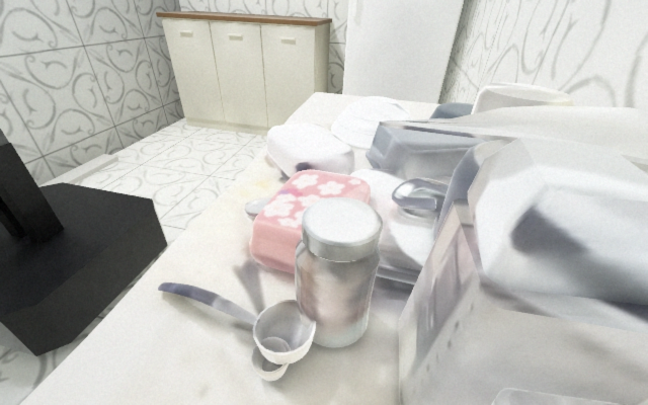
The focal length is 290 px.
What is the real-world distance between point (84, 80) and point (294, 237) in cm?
229.6

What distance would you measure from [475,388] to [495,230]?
9.9cm

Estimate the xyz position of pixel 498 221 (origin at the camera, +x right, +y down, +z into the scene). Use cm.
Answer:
(8.8, 0.9, 14.5)

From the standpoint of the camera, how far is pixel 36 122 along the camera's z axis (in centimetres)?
164.3

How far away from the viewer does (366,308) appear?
0.260 metres

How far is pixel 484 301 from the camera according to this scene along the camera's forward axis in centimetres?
13.8

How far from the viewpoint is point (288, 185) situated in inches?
16.22

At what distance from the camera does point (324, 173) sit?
0.447 meters

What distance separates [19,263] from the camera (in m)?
0.956

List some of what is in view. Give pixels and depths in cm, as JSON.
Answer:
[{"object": "utensil", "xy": [273, 317], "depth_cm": 27.2}, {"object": "container", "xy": [315, 298], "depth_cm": 23.7}]

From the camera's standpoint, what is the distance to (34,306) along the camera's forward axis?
0.837m

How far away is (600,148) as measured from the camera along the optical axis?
0.162 metres

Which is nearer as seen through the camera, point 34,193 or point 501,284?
point 501,284

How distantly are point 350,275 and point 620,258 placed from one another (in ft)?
0.483

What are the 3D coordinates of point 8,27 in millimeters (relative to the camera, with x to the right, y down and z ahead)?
(-1586, -878, 1460)

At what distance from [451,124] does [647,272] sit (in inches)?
12.23

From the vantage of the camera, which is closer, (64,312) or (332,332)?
(332,332)

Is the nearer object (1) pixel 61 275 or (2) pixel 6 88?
(1) pixel 61 275
